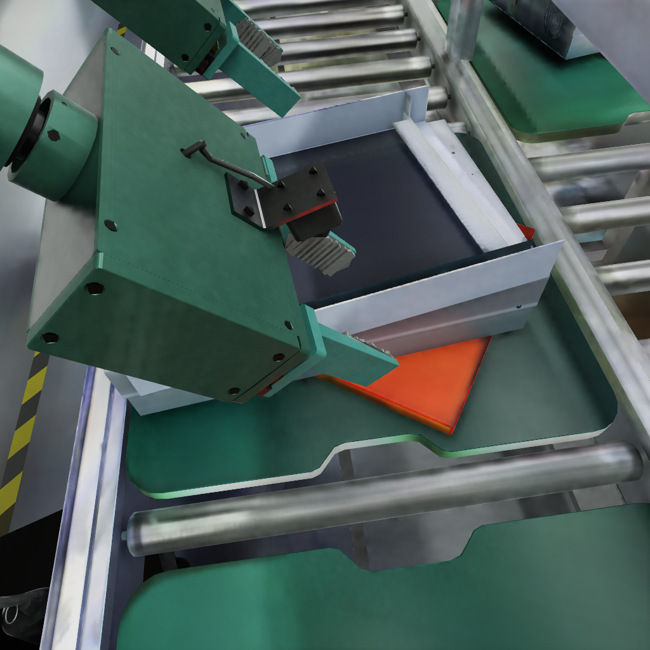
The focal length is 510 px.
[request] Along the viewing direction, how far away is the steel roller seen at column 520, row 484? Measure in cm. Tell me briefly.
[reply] 47.3 centimeters or so.
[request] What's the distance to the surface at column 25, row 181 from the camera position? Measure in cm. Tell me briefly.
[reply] Maybe 17.7 centimeters.
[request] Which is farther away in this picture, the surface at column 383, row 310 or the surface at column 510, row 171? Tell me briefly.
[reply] The surface at column 510, row 171 is further.
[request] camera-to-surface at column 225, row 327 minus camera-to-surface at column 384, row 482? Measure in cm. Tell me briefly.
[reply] Approximately -30.6 centimeters.
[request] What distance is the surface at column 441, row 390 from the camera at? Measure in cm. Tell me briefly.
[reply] About 49.1 centimeters from the camera.
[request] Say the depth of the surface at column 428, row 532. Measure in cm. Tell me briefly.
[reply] Close to 115.6 centimeters.
